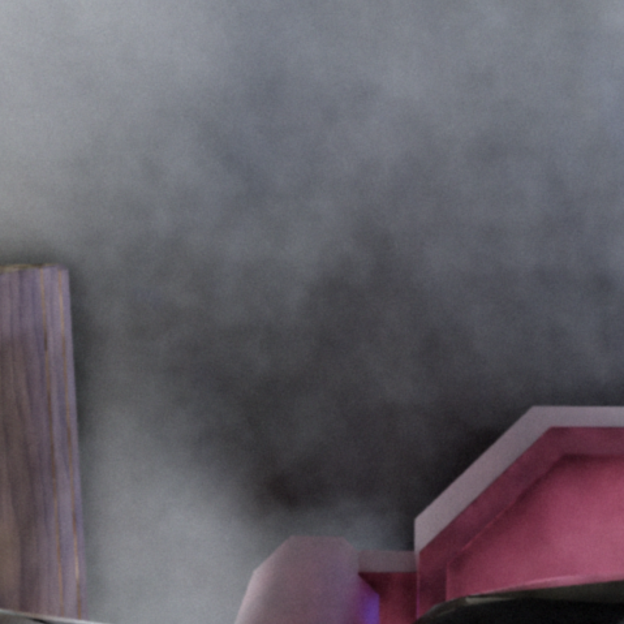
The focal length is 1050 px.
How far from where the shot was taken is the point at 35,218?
0.17 metres

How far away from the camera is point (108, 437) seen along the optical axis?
174mm

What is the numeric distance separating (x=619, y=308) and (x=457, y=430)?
3.3 centimetres

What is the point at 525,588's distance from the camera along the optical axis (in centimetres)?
10.7

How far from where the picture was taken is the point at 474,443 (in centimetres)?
17.0

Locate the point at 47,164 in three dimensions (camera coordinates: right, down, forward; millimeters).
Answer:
(-42, -23, 171)

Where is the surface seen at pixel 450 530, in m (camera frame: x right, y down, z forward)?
(0.018, 0.028, 0.132)

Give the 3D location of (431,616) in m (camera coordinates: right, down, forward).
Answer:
(0.014, 0.034, 0.117)

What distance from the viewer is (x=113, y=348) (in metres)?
0.17

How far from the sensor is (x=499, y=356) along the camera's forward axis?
0.553 feet

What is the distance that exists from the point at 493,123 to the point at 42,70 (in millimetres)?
72

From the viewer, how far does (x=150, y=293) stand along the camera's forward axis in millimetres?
171

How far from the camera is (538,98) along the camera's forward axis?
16.5 centimetres

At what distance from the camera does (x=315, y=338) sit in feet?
0.56
